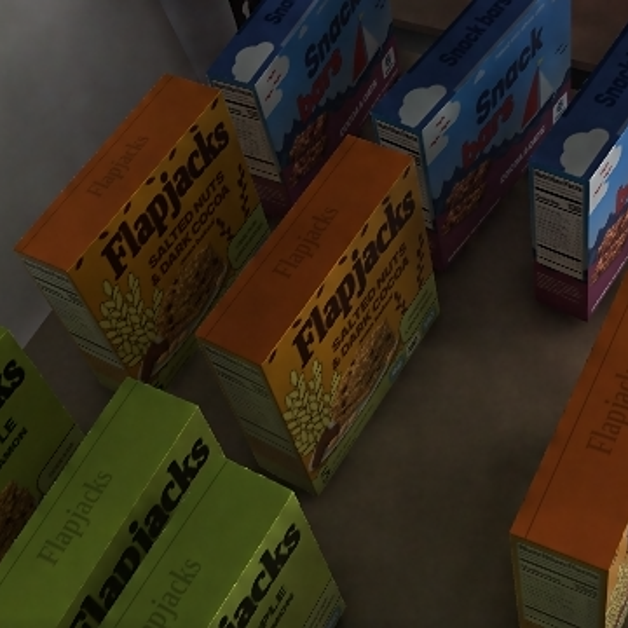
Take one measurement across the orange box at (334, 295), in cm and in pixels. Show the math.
Physical size ≈ 17.6 cm
Endpoints: (244, 433), (416, 171)
Size in pixels = √((416 - 244)² + (433 - 171)²) = 313 px
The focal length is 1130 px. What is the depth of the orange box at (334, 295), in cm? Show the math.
Depth = focal length × physical size / size in pixels = 1130 × 17.6 / 313 = 63.5 cm
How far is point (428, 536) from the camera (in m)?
0.652
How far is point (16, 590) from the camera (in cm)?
51.4
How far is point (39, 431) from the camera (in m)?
0.658
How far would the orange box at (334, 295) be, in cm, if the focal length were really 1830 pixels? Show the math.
Depth = focal length × physical size / size in pixels = 1830 × 17.6 / 313 = 102.9 cm
